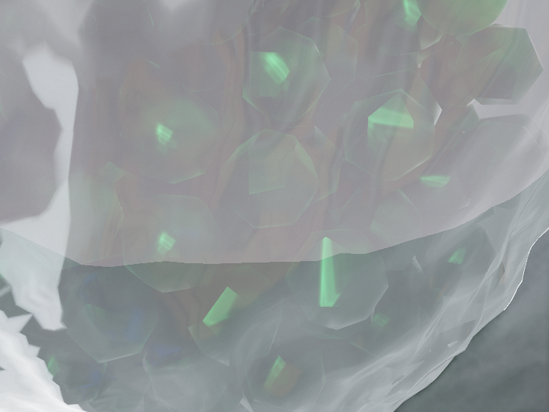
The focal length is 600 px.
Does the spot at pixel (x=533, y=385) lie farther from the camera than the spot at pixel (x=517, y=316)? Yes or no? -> no
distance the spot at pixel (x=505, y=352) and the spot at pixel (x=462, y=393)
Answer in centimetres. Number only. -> 2.6
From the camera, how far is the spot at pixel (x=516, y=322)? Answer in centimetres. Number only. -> 29.1
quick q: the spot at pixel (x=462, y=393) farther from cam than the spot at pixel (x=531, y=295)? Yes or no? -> no
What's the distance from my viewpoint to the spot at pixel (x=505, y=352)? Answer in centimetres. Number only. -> 26.6
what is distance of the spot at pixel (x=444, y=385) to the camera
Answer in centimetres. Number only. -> 29.2
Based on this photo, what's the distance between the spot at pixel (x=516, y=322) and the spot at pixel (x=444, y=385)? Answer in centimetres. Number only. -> 4.6
